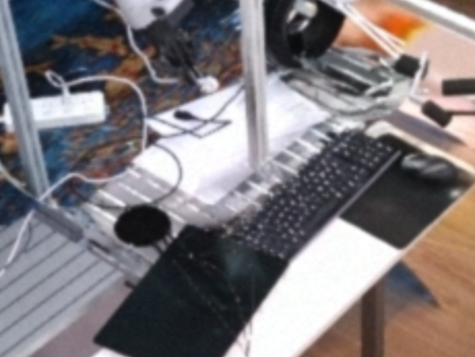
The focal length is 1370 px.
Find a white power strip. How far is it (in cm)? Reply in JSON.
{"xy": [54, 118], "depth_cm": 284.0}
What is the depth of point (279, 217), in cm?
257.9
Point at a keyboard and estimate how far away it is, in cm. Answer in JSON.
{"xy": [321, 203], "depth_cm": 259.9}
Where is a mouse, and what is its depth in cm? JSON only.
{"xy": [449, 174], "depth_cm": 263.4}
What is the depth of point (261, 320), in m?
2.40
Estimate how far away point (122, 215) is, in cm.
262.3
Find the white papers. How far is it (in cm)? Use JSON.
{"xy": [207, 168], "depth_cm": 271.2}
